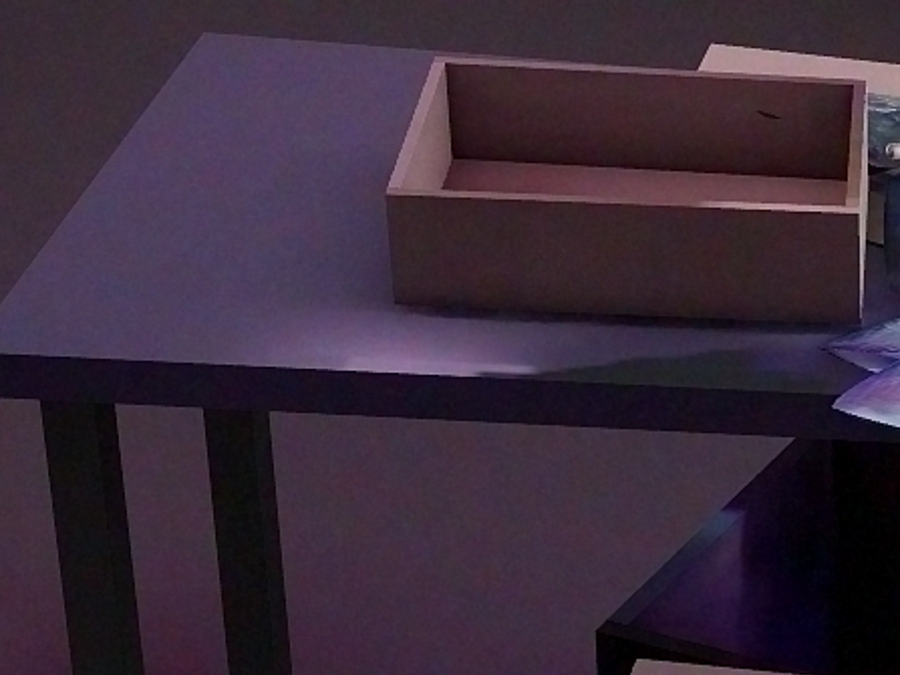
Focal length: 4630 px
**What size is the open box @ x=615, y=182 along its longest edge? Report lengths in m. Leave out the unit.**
0.3

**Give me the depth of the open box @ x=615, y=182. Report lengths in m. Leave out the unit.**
3.0

